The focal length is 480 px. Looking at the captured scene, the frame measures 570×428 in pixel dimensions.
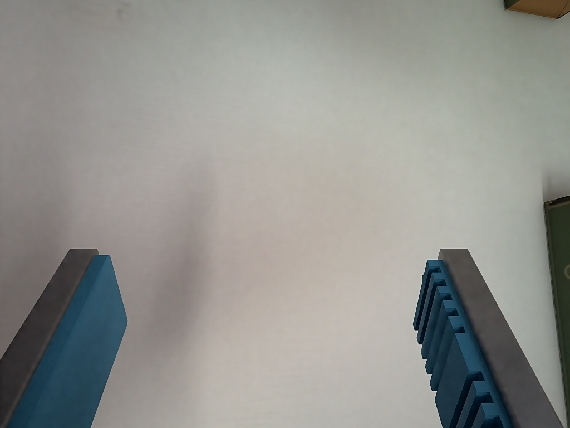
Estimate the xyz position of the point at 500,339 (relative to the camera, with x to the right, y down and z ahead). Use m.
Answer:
(0.037, 0.022, 0.082)

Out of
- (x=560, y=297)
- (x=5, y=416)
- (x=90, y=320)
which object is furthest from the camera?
(x=560, y=297)

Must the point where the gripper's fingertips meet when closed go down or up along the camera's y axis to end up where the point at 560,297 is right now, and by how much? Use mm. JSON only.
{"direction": "down", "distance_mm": 44}

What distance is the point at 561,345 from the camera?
347 millimetres

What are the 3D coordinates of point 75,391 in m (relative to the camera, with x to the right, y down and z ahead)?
(-0.038, 0.032, 0.085)

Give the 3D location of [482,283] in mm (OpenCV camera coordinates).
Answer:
(39, 14, 93)

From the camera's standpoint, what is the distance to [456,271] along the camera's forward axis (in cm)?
9.6

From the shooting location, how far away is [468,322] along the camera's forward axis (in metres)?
0.087

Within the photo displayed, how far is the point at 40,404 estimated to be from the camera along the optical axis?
0.073m

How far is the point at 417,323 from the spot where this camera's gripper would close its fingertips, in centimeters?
3.5

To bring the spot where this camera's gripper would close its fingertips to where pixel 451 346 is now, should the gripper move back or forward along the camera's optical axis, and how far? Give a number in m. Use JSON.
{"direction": "back", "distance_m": 0.021}

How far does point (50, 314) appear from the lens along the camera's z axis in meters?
0.087

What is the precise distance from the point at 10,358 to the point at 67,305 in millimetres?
13

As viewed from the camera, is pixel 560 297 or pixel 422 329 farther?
pixel 560 297

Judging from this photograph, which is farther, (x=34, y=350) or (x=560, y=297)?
(x=560, y=297)

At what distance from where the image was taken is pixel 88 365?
0.298 ft

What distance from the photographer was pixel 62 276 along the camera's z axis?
95 mm

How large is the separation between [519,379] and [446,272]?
1.06 inches

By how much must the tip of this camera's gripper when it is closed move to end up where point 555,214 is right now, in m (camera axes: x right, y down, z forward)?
(0.210, -0.016, 0.255)

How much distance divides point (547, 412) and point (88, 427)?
0.080 meters

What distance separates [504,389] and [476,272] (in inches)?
1.07

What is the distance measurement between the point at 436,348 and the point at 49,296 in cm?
7.6

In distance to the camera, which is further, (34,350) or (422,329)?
(422,329)

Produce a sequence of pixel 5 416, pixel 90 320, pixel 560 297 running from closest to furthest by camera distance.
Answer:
pixel 5 416
pixel 90 320
pixel 560 297

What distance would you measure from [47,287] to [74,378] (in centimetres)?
1.9

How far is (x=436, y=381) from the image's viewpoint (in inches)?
3.77

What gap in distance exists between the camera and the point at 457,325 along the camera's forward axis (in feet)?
0.284
